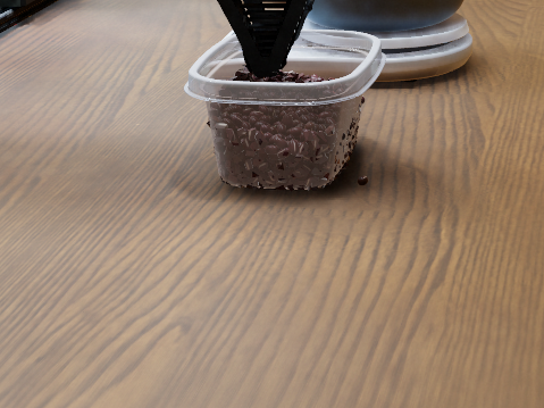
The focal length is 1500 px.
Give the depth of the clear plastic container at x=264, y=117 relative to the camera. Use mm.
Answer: 952
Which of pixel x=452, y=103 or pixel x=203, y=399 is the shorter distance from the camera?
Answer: pixel x=203, y=399
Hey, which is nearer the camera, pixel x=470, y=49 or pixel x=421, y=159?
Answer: pixel x=421, y=159
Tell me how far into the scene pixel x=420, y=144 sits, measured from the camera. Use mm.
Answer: 1066
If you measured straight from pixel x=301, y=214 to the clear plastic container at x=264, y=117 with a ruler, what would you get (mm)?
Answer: 68
